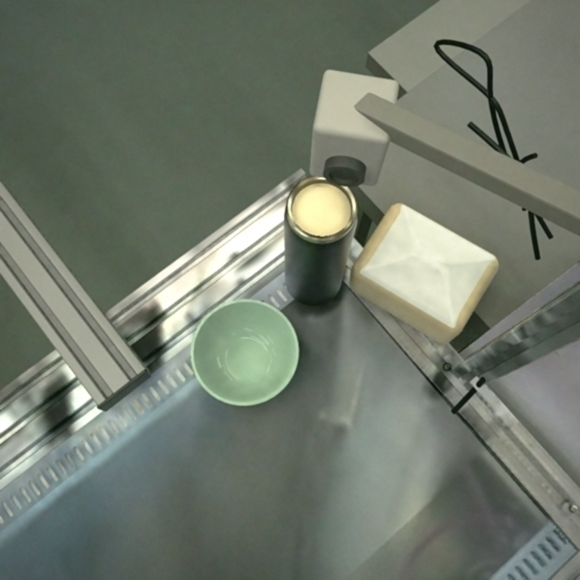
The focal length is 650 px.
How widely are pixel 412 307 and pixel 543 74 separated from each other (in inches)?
14.78

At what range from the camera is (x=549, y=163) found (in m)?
0.78

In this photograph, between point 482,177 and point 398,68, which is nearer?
point 482,177

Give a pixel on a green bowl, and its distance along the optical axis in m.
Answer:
(223,350), 0.711 m

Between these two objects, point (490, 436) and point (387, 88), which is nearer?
point (387, 88)

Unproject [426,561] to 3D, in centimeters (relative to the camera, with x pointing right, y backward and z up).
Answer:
(13.7, -65.9, -27.4)

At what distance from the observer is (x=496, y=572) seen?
659 mm

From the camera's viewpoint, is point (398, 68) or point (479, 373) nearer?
point (479, 373)

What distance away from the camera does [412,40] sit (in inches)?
32.46

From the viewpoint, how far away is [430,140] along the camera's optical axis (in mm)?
375

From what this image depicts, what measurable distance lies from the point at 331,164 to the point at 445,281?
0.26 meters

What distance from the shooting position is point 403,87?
0.81 m

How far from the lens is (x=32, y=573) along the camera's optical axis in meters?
0.65

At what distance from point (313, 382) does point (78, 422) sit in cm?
25.5

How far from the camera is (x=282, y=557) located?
0.66 meters

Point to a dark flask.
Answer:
(313, 222)

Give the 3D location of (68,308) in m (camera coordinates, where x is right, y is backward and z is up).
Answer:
(-0.235, -0.693, -0.020)

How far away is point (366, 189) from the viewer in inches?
30.15

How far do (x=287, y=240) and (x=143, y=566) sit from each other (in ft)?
1.18
